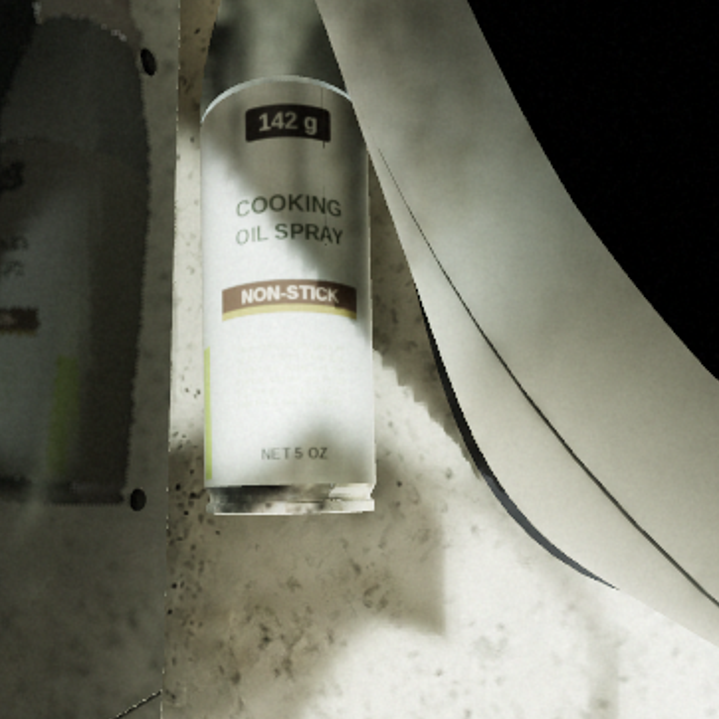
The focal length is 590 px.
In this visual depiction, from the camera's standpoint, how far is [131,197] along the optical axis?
0.615ft

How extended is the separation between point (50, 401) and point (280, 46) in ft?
0.377

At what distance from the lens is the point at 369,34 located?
2.8cm

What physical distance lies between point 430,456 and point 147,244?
0.116 meters

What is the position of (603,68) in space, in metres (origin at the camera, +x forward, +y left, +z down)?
(0.040, -0.013, -0.015)

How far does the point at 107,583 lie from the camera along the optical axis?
6.12 inches

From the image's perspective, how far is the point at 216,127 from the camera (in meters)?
0.182

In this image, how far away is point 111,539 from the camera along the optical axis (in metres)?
0.160

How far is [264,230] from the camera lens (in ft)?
0.554

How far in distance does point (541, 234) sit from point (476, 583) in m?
0.184

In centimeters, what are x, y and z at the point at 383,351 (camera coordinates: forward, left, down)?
(20.9, -0.5, 0.1)

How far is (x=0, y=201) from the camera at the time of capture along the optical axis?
0.135m

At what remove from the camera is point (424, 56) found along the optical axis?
21 mm

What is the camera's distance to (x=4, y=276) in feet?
0.438

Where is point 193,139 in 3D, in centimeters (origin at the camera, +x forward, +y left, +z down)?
(24.6, 7.0, -8.1)
